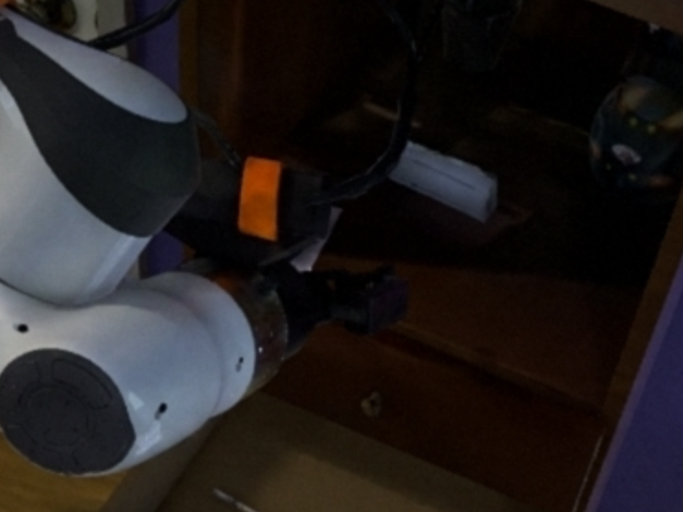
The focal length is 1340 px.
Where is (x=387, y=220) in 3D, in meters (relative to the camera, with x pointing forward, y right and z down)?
(1.103, 0.038, -0.029)

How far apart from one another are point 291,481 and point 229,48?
415mm

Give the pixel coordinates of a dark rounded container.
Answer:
(654, 137)

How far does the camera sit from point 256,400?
1.262m

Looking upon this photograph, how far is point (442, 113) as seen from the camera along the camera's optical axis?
1201mm

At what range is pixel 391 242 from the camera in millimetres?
1086

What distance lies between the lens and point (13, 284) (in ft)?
2.314

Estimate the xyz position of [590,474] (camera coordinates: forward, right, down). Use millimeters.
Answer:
(1041, 196, 173)

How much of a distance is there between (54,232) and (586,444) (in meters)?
0.470

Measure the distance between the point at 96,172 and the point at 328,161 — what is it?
1.599 ft

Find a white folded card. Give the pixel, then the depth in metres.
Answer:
(470, 192), 1.104 metres

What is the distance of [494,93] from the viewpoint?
1.218 m

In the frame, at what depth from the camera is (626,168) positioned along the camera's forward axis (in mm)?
1095

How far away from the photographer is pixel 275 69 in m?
1.079

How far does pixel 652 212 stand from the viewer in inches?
44.64
